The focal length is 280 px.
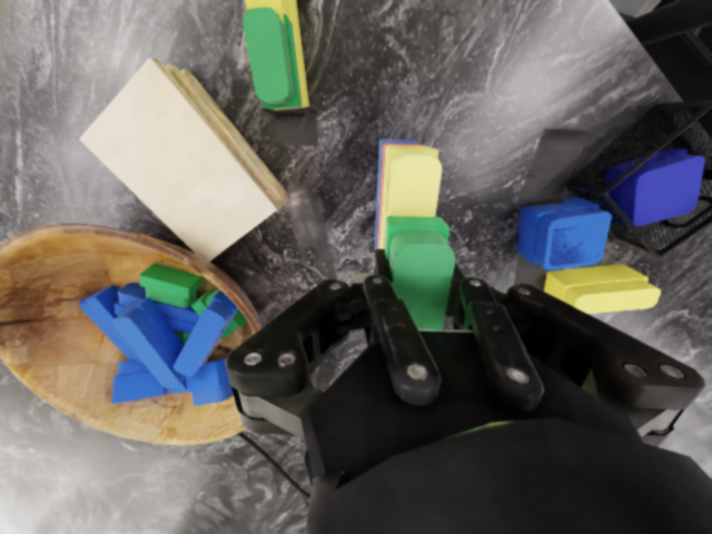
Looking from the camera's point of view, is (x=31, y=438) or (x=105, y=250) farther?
(x=31, y=438)

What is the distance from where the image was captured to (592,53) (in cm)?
27.3

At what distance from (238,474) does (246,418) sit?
71.4cm

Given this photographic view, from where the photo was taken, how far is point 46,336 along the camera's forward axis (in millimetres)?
382

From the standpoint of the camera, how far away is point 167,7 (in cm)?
26.9

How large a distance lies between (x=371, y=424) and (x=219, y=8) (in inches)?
14.67

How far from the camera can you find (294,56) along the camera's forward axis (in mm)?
243

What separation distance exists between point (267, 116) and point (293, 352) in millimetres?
303

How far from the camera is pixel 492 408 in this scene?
0.230 ft

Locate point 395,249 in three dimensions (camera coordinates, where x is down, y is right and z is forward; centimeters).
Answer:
(-0.8, 1.9, 13.3)

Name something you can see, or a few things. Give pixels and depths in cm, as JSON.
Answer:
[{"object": "green block", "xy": [273, 66], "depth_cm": 22.2}, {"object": "long blue block", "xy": [188, 363], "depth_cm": 37.1}, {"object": "black mesh tray", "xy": [682, 144], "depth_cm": 30.2}]

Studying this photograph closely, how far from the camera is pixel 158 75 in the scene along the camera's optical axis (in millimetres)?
242

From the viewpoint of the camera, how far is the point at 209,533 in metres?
0.758

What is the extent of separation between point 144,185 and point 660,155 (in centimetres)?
53.9

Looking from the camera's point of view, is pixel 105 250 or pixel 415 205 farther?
pixel 105 250

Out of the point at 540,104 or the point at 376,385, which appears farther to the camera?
the point at 540,104

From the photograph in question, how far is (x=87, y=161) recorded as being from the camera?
1.100ft

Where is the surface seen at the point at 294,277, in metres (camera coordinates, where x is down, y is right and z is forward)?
(0.015, -0.087, 0.396)
